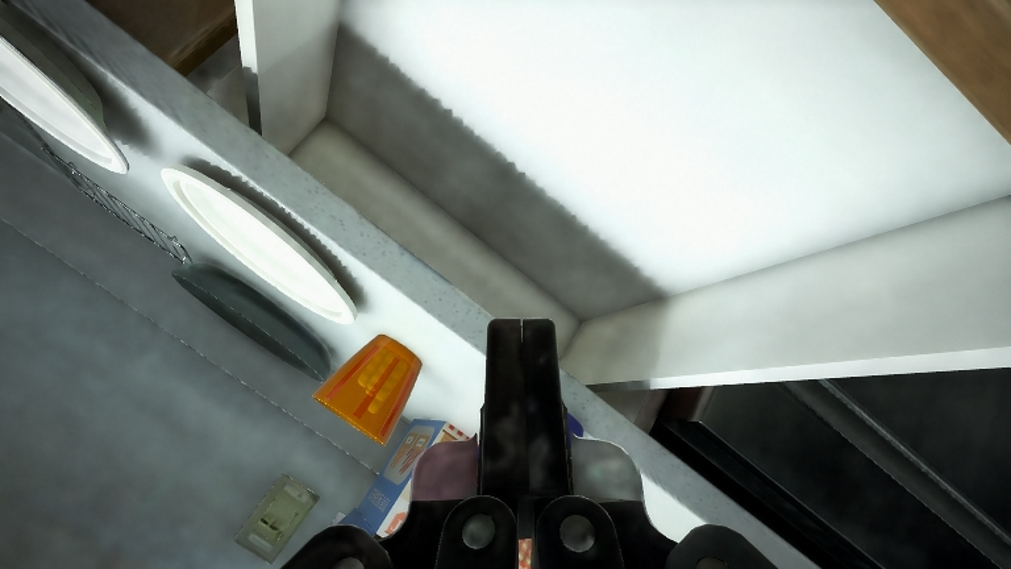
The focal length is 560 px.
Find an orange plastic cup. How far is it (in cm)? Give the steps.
Position in the image: (358, 399)
Edges: (345, 363), (405, 404)
Size in the image = √((405 - 345)² + (404 - 363)²) = 73 px
Physical size ≈ 6.5 cm
Distance = focal length × physical size / size in the image = 560 × 6.5 / 73 = 49.9 cm
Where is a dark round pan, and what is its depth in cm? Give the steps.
Position in the image: (206, 275)
Edges: (183, 264), (331, 370)
Size in the image = √((331 - 183)² + (370 - 264)²) = 182 px
Physical size ≈ 23.1 cm
Distance = focal length × physical size / size in the image = 560 × 23.1 / 182 = 71.1 cm
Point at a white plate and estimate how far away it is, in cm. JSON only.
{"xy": [279, 262], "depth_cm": 50.3}
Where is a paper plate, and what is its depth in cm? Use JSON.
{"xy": [49, 92], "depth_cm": 41.0}
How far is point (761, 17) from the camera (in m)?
0.267
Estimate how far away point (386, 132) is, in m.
0.548
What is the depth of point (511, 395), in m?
0.099
